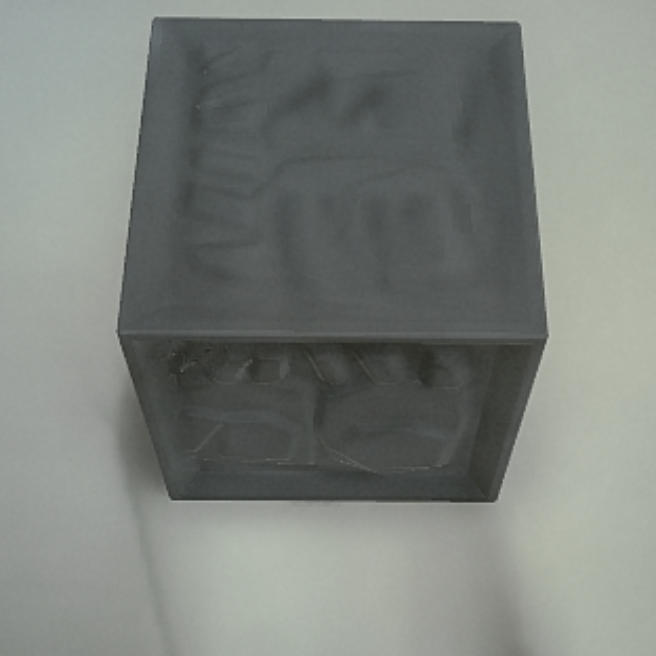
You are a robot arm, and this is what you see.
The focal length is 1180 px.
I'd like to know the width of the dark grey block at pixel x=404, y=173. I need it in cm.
Roughly 5.3cm.
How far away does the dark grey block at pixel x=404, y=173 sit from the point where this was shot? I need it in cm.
Roughly 15.8cm.
